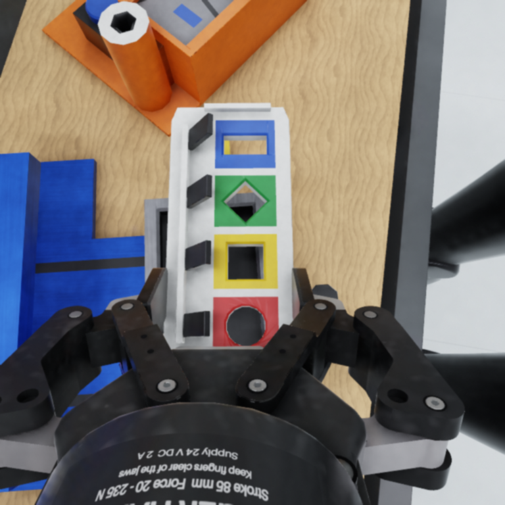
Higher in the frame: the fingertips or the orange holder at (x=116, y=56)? the orange holder at (x=116, y=56)
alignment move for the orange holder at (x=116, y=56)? 85mm to the left; 110mm up
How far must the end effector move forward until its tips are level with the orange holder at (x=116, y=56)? approximately 134mm
